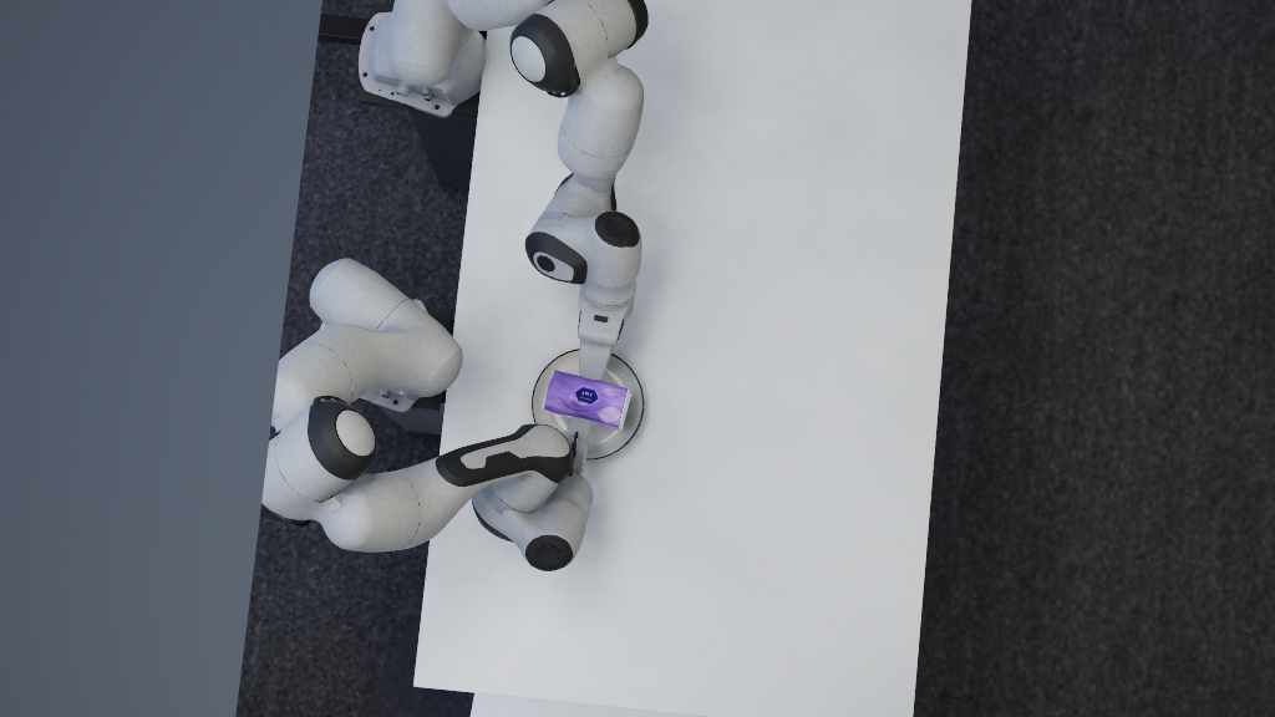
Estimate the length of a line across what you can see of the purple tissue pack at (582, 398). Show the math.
Actual span: about 13.1 cm
Endpoints: (546, 389), (627, 410)
Span in the image = sqrt((627 - 546)^2 + (410 - 389)^2) = 84 px
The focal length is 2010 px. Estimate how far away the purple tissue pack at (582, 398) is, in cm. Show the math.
Depth = focal length * actual span / span in the image = 2010 * 13.1 / 84 = 313.5 cm
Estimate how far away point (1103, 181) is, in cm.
409.7
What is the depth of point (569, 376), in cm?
316.2
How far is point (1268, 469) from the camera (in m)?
4.026
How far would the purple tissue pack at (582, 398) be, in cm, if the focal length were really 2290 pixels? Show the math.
Depth = focal length * actual span / span in the image = 2290 * 13.1 / 84 = 357.1 cm
